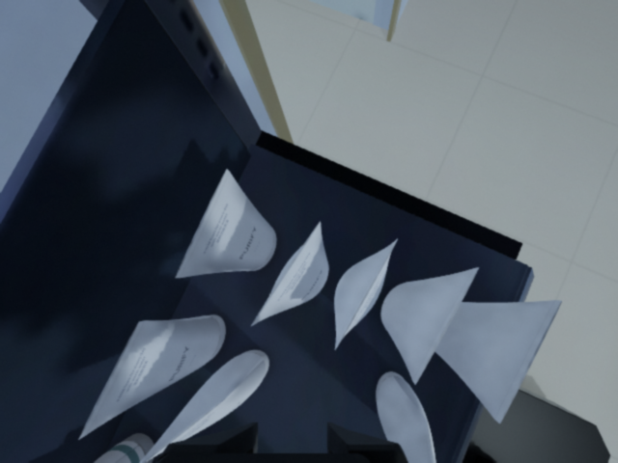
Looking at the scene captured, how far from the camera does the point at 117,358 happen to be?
1.026 feet

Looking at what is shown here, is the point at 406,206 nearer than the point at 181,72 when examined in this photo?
No

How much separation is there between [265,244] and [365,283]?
0.133m

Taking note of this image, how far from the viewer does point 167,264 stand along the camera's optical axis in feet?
1.075

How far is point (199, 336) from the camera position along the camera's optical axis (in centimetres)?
30.6

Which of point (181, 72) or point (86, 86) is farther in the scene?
point (181, 72)

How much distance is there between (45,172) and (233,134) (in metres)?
0.190

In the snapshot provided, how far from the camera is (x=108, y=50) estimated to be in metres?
0.177

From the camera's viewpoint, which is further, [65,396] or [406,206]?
[406,206]

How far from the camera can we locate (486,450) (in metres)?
1.068

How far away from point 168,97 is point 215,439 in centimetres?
20.5

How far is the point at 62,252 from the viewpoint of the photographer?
204 mm

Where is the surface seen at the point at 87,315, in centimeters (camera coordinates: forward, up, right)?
(24.9, -6.0, -15.8)

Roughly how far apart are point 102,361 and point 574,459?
1.350 m

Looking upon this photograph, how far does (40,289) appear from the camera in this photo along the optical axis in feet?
0.655

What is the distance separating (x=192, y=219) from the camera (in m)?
0.337

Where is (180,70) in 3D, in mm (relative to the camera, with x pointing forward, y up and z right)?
(233, 107, -86)
